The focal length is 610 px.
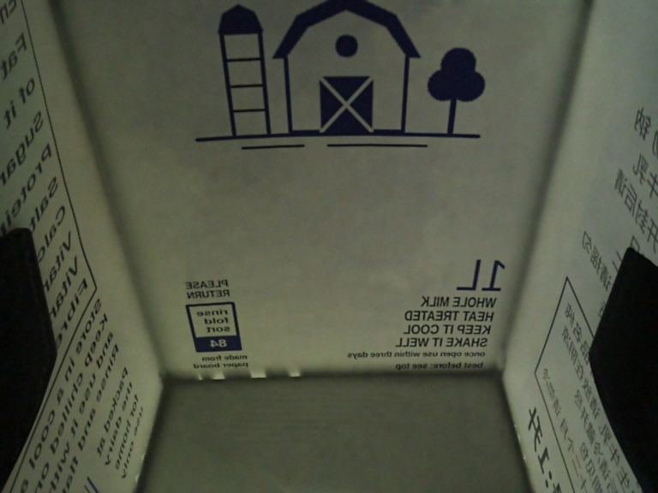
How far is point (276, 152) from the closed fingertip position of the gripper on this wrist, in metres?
0.031

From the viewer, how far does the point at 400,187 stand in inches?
3.97

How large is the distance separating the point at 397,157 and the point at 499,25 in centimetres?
2.5

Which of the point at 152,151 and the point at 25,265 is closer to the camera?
the point at 25,265

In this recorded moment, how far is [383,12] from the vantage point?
82 mm

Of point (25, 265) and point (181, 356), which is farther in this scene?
point (181, 356)

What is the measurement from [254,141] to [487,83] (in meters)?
0.036

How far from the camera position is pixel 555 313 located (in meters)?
0.097

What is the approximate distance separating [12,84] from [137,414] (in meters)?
0.071

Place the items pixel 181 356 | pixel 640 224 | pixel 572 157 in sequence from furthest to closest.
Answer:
pixel 181 356, pixel 572 157, pixel 640 224

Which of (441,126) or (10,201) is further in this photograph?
(441,126)

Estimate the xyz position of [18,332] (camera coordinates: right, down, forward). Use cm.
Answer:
(-3.5, 1.0, 6.8)

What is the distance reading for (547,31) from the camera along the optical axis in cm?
8.1

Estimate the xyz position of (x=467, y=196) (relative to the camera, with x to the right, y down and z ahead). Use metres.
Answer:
(0.023, -0.008, 0.101)

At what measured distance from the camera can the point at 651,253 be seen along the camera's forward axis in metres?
0.064

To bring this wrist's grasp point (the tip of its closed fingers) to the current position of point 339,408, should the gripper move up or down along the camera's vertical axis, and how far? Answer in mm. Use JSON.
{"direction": "down", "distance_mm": 29}

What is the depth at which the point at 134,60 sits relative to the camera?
8.5 centimetres

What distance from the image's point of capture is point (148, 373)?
0.122 m

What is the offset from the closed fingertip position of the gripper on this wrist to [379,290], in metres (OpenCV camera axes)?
(0.010, 0.004, 0.042)

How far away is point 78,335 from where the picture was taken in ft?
0.297

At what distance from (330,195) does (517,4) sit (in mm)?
41

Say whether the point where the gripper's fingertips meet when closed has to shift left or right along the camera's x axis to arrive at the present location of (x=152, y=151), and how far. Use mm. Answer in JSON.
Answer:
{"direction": "left", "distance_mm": 27}

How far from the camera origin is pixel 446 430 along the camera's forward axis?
0.123 meters

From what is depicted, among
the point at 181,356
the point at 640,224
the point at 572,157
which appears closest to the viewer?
the point at 640,224

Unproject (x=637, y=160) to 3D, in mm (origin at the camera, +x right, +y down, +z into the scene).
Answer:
(33, -9, 65)

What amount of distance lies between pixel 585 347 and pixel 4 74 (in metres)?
0.080
